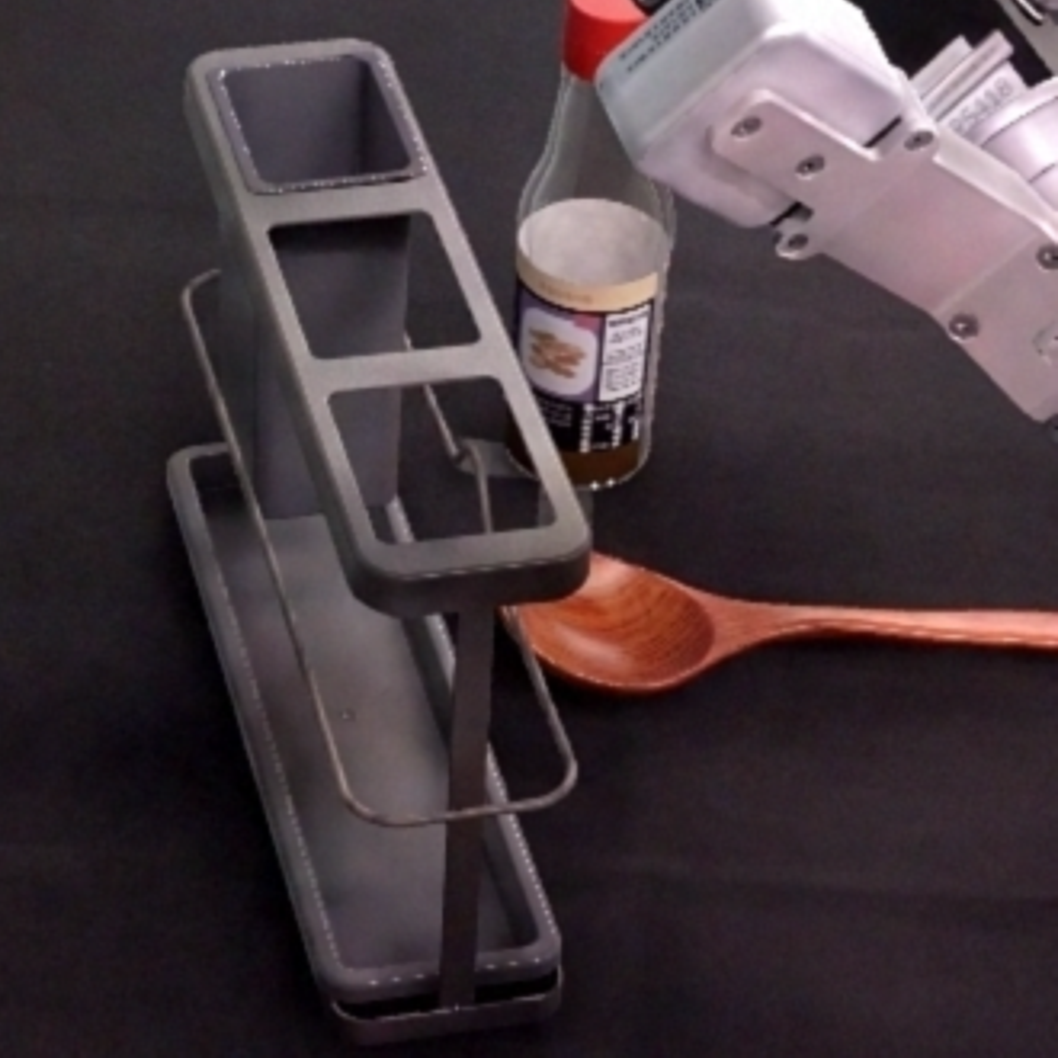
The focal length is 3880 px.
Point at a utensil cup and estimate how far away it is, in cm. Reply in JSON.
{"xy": [315, 145], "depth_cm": 112.3}
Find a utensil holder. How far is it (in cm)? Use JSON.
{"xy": [460, 588], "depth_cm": 93.6}
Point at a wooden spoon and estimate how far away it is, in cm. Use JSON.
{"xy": [617, 607], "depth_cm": 116.0}
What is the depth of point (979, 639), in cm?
114.1
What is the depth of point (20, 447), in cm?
122.4
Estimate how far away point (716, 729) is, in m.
1.127
